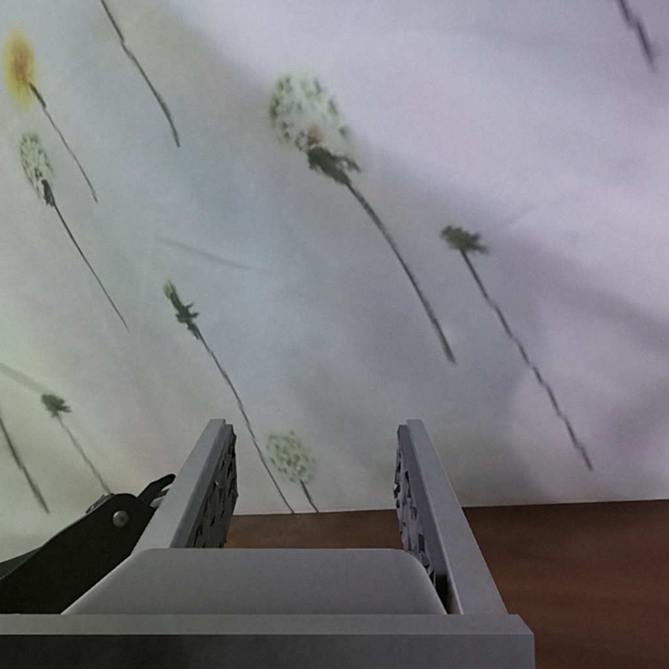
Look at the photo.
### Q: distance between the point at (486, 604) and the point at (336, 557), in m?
0.052

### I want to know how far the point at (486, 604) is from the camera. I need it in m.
0.078

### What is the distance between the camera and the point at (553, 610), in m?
0.324

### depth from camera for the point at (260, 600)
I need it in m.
0.030

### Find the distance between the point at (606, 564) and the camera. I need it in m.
0.342

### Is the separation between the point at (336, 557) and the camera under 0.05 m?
yes

